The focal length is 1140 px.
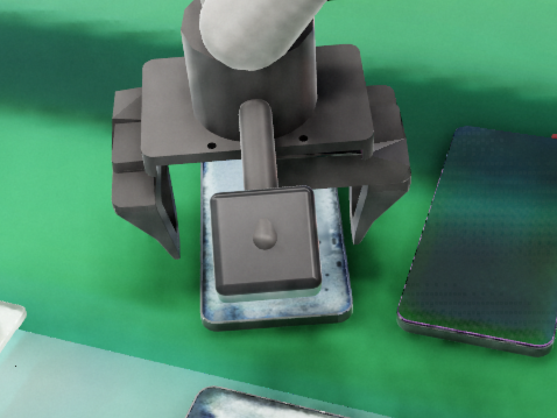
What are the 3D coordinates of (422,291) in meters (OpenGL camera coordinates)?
(0.072, -0.042, -0.573)

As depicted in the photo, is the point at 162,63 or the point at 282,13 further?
the point at 162,63

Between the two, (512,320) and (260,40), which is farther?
(512,320)

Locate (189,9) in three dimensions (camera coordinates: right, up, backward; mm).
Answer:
(-38, 85, -487)

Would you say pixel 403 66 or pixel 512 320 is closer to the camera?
pixel 512 320

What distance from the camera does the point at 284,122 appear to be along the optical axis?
492mm

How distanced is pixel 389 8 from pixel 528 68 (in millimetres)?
115

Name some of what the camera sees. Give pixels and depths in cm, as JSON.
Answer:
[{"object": "black phone", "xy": [514, 214], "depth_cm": 61.3}]

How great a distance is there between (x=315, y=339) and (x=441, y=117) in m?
0.196

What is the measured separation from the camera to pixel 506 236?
23.62 inches

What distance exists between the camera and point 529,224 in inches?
23.88

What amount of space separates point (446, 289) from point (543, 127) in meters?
0.161

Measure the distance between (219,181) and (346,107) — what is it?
0.160 m

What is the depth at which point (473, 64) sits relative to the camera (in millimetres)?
738

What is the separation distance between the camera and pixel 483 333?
550 mm

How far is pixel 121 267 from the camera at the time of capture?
0.612 metres

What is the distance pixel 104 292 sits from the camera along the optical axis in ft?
1.963

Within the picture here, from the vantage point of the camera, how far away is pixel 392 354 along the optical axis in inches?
21.91
